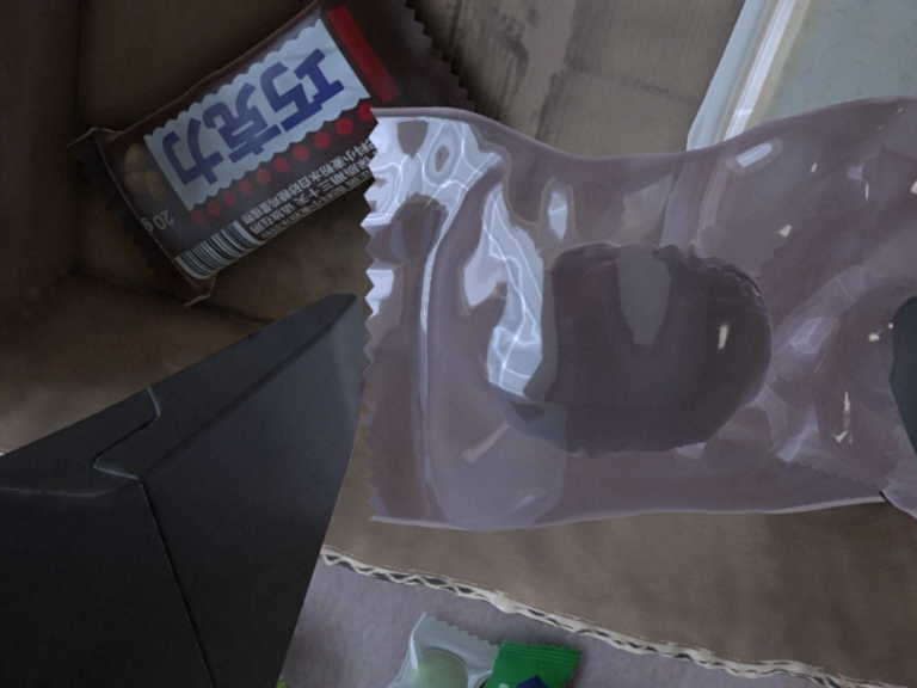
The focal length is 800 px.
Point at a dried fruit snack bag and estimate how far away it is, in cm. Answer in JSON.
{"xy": [617, 277], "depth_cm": 8.5}
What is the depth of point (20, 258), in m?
0.169
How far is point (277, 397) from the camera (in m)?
0.080
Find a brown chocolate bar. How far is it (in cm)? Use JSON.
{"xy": [237, 149], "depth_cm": 15.8}
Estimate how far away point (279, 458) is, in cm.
8.2
